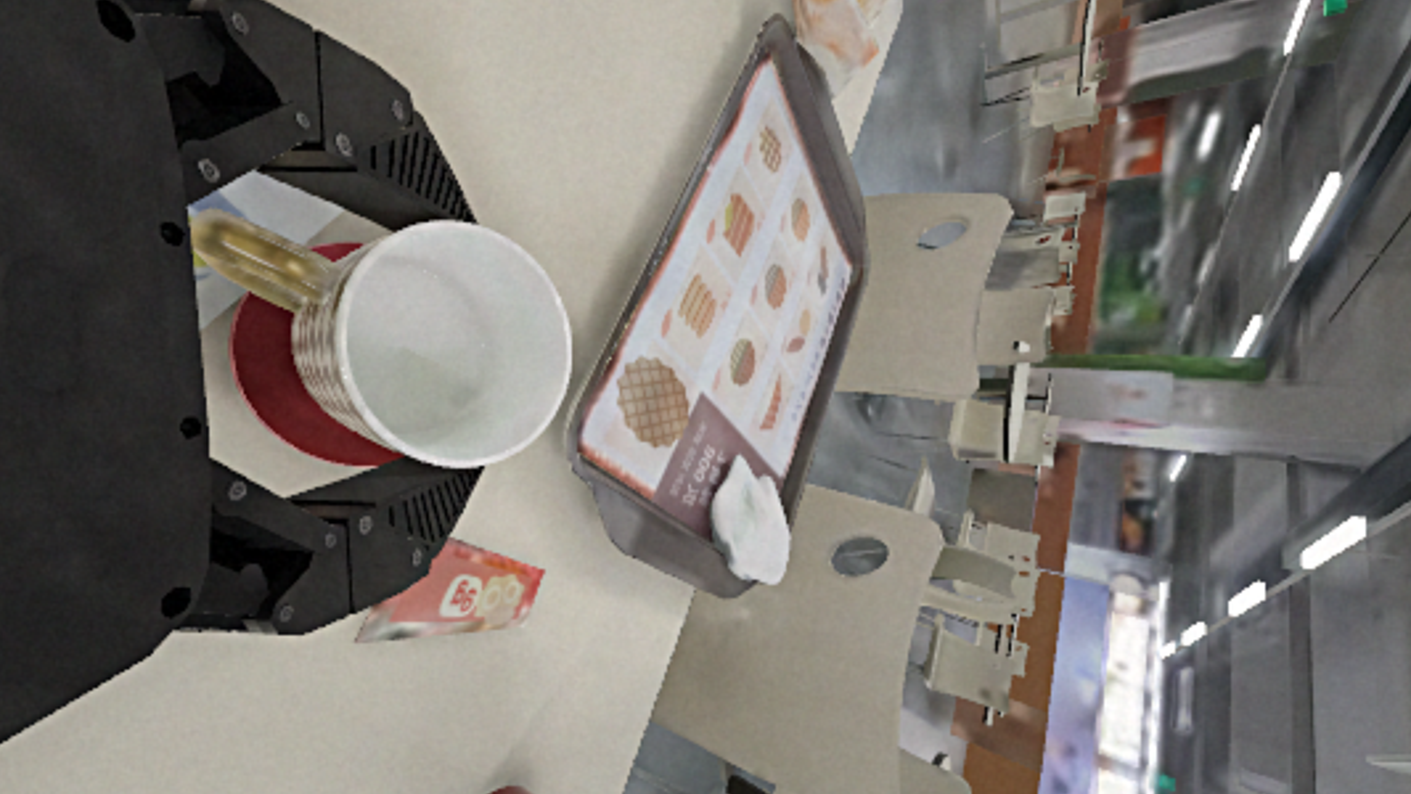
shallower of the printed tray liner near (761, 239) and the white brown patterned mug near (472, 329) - The white brown patterned mug.
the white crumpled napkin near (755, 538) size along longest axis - 10.6 cm.
